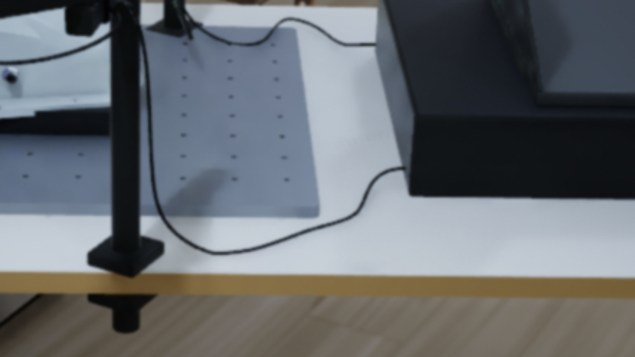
What's the camera depth reading for the spot at x=553, y=137? A rough figure will do. Tell me briefly. -> Maybe 1.7m.
How far off is the spot at x=496, y=45 from whoever took this picture? A rough figure will do. Tell me briefly. -> 1.9m or so.
What depth would a depth sensor at the camera report for the spot at x=225, y=166? A rough figure will do. Tell me briefly. -> 1.8m or so.
Tell me how far it is between the spot at x=444, y=28 and the spot at x=185, y=120. A rough figure will do. Tell me briefly. -> Close to 0.3m.
At what distance from the camera does the spot at x=48, y=200 appear? A rough figure will do. Tell me briefly. -> Roughly 1.7m.
Camera-to-spot at x=474, y=123 range? A rough figure will do. Tell me briefly. -> Somewhere near 1.7m.
Estimate the distance from the camera to the spot at x=444, y=28. A rough figure will do. Tell me briefly. -> Looks like 1.9m.
distance camera the spot at x=185, y=120
A rough figure will do. Tell me briefly. -> Around 1.9m.
